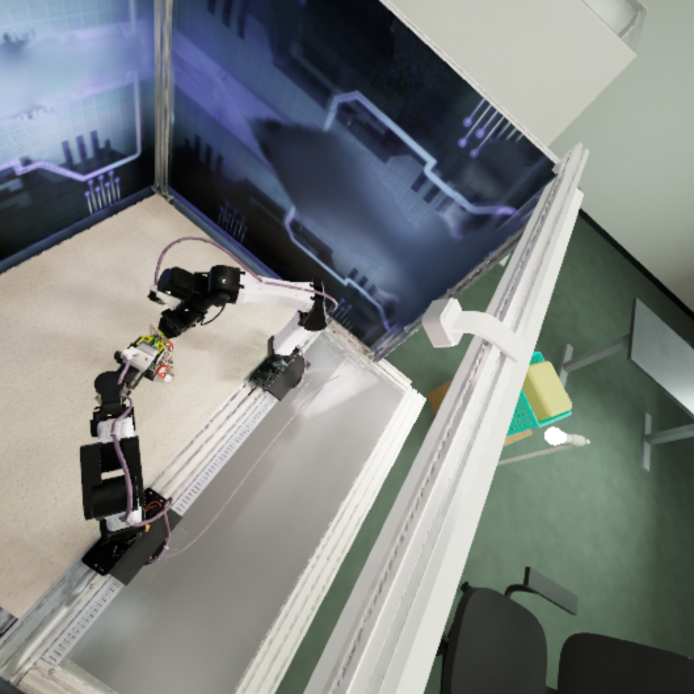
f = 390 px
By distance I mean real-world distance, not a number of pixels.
Distance from the point at x=576, y=83 to the point at x=51, y=242? Reply in plain English.
Around 1.988 m.
Now find how far the point at x=13, y=266 is from the point at x=467, y=236. Reply in plain English.
Around 1.348 m, point to point.
What's the distance to the point at x=148, y=455 from the camera position? Reply in plain English.
I'd estimate 1.107 m.
The point at x=51, y=242 — depth? Reply in plain English.
Approximately 1.292 m.
